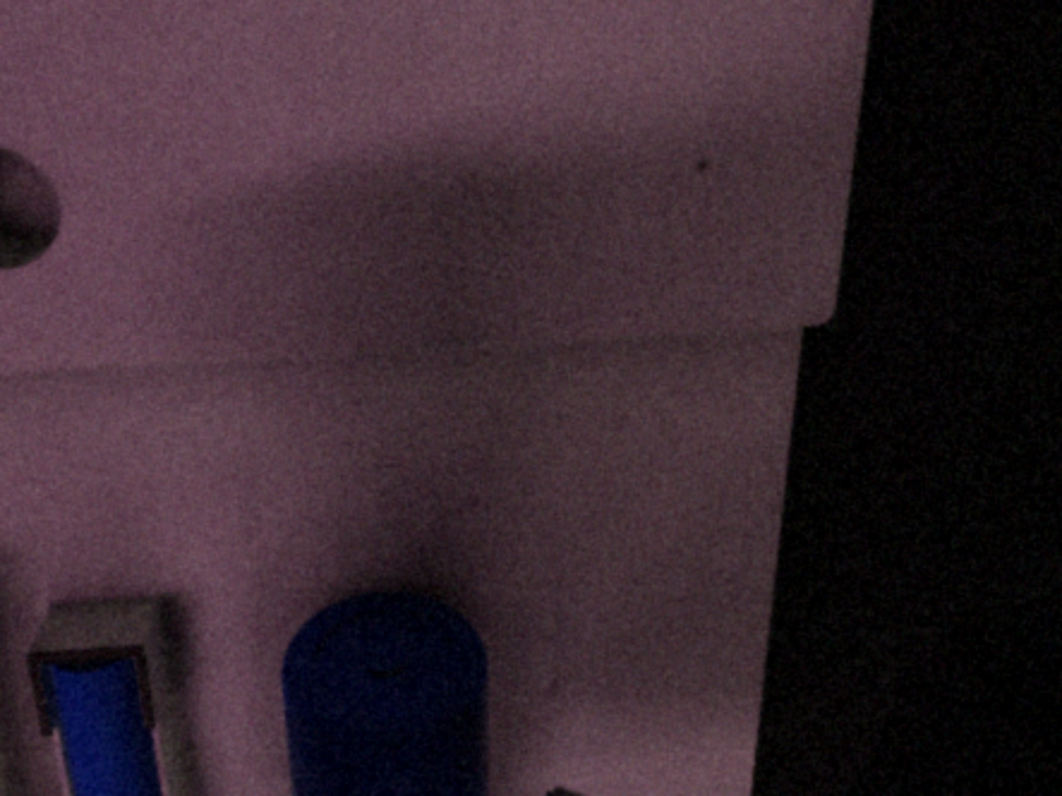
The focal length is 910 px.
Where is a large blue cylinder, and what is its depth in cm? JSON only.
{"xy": [384, 792], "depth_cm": 13.3}
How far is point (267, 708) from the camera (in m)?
0.168
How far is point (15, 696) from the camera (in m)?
0.163
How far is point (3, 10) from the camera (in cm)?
11.4
